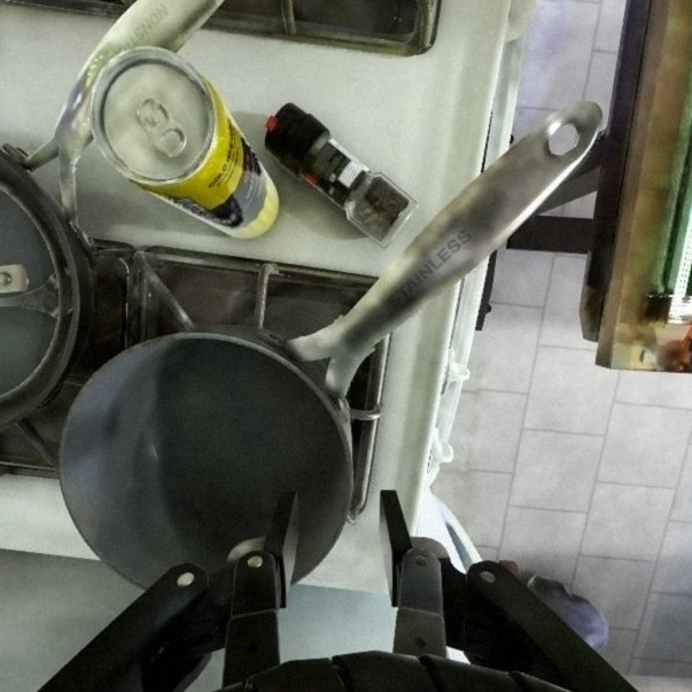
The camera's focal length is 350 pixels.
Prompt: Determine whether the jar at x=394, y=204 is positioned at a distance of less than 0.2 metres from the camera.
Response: No

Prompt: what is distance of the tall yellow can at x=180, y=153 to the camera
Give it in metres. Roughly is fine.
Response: 0.15 metres

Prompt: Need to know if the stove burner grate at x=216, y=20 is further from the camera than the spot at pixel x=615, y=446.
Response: No

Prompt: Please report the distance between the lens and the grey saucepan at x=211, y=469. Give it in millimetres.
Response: 280 millimetres

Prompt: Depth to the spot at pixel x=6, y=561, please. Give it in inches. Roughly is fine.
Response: 14 inches

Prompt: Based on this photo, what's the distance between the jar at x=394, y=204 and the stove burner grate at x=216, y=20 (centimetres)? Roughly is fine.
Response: 20 centimetres

